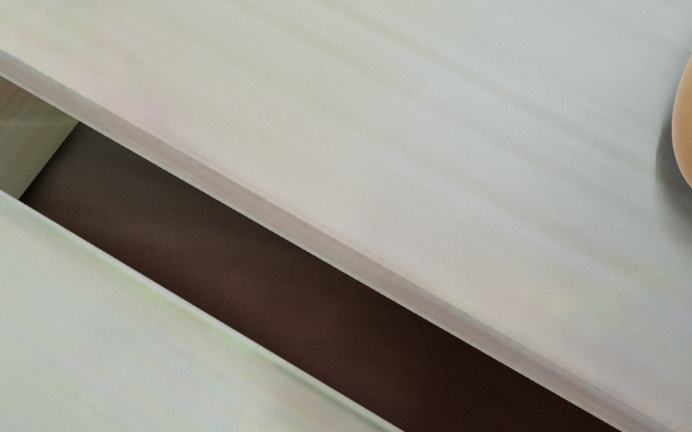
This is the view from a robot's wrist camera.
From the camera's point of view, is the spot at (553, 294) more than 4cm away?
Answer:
Yep
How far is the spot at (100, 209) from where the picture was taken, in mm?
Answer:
201mm
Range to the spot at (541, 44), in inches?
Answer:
3.6in
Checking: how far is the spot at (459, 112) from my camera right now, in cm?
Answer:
8.9cm
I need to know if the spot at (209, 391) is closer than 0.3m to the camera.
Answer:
Yep
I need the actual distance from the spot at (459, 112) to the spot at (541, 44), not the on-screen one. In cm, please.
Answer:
1.1cm
